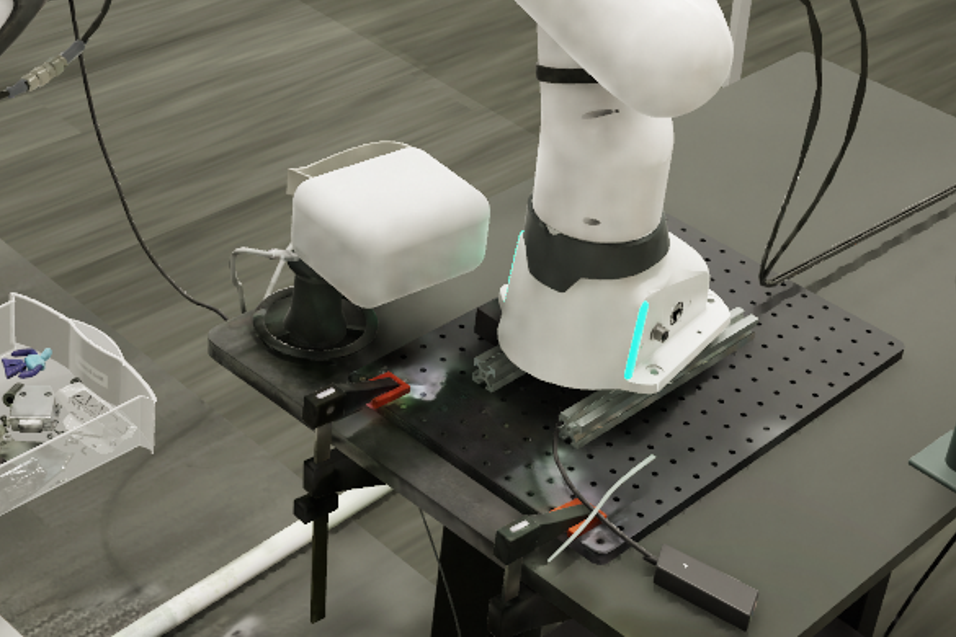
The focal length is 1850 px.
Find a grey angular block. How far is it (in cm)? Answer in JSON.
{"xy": [33, 414], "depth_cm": 129.0}
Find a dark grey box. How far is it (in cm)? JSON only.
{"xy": [696, 574], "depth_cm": 145.9}
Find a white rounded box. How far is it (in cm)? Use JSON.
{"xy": [384, 222], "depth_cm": 158.8}
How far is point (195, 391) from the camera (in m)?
2.80
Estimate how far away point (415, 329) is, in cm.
173.7
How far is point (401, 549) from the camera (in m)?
2.55
